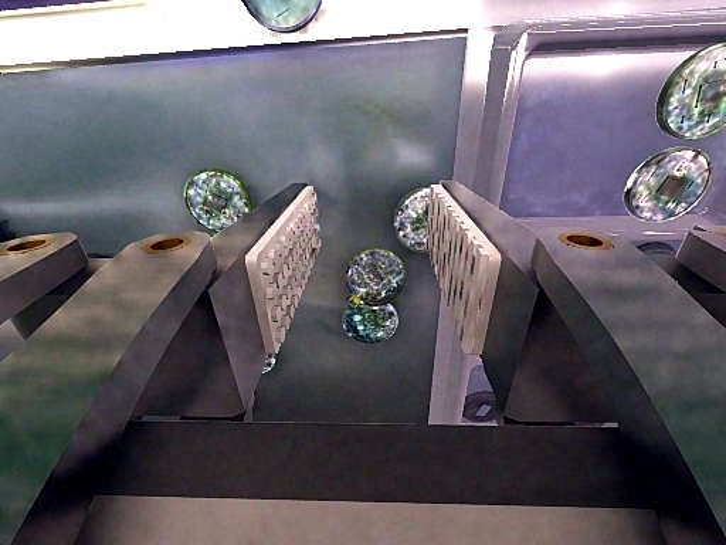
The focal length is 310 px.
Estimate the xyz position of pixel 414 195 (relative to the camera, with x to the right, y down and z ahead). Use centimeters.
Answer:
(2.1, -3.2, 12.7)

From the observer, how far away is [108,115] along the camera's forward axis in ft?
0.399

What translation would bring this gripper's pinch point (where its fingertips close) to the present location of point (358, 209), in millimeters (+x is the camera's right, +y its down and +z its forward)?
(-6, -10, 34)

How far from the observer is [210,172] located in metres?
0.126

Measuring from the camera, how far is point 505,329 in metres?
0.048

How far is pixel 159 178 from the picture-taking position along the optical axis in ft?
0.434

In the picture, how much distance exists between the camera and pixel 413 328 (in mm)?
165

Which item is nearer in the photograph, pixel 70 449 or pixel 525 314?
pixel 70 449

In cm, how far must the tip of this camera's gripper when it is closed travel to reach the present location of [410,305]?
7.0

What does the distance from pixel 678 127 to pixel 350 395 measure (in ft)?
0.632

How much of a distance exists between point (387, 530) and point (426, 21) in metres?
0.132

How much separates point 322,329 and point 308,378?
0.038 m

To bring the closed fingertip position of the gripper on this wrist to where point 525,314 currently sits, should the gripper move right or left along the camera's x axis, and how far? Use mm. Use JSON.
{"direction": "right", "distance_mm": 19}

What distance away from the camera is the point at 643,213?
0.406 feet

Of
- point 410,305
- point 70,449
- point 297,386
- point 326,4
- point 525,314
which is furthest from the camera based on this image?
point 297,386

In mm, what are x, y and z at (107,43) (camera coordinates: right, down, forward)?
(-91, -81, 109)

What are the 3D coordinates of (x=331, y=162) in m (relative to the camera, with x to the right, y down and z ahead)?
(-0.013, -0.045, 0.127)

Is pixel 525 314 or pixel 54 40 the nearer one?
pixel 525 314

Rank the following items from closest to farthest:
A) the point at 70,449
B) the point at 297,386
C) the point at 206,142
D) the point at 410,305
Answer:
the point at 70,449
the point at 206,142
the point at 410,305
the point at 297,386

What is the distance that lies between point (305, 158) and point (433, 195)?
0.061 meters

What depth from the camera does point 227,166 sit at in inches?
5.08

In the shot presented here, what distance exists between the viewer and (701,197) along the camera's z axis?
0.393 feet

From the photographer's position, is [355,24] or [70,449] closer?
[70,449]

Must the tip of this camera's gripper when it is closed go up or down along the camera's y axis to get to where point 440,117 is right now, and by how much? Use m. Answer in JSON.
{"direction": "up", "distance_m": 0.042}

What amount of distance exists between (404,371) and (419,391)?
19mm

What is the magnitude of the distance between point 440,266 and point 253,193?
0.091m

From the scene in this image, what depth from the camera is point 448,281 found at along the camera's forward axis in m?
0.073
